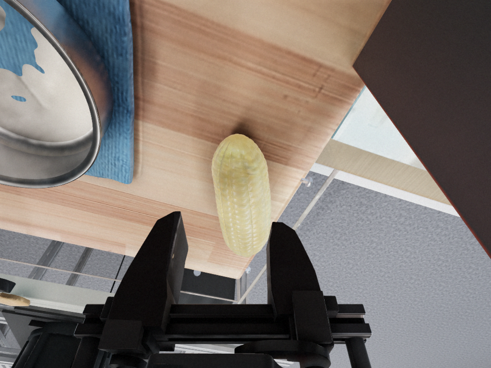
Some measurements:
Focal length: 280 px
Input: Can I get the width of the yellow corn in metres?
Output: 0.031 m
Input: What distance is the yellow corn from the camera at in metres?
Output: 0.143 m
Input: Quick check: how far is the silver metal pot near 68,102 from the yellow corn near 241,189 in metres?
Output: 0.098 m
